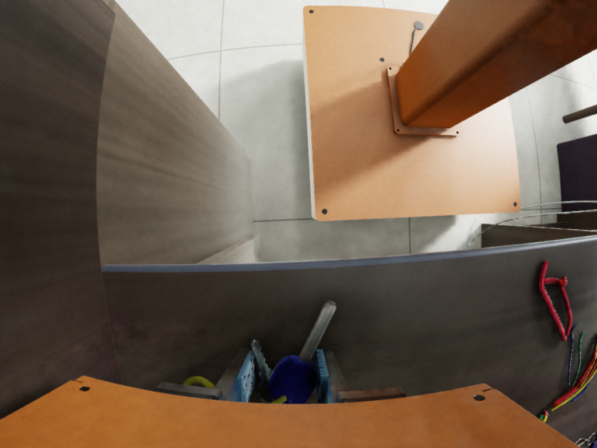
quick check: the surface at (477, 209) or the red lanyard near (544, 265) closer to cam? -> The red lanyard near (544, 265).
Could you estimate how far the keys near (286, 374) is from the camera? -> Roughly 164mm.
Quick check: how far is the keys near (286, 374) from the surface at (76, 48)? -> Roughly 250mm.
Measure how far the multicolored braided strap near (578, 385) and the red lanyard near (544, 265) are from each other. -> Roughly 153mm.
Taking 400mm as the threshold, is the surface at (580, 357) beyond it from the camera? Return a boolean. -> False
Camera distance of the surface at (42, 367)? -> Roughly 113mm.
Is the surface at (201, 6) more in the foreground than the multicolored braided strap near (578, 385)? Return a boolean. -> False
What's the camera depth reading for the surface at (395, 350)? -> Roughly 189mm.
